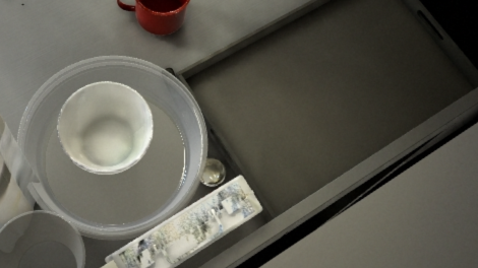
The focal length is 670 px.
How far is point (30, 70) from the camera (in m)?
1.040
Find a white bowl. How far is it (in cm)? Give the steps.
Position in the image: (109, 124)
Opposite edges: (71, 161), (139, 94)
Span in pixels = √((139 - 71)² + (161 - 94)²) = 95 px
Real span ≈ 13.1 cm
Depth = focal length × real span / span in pixels = 670 × 13.1 / 95 = 92.4 cm
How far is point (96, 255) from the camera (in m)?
0.938
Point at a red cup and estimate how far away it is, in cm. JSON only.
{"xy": [168, 7], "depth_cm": 109.7}
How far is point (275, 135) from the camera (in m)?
1.019
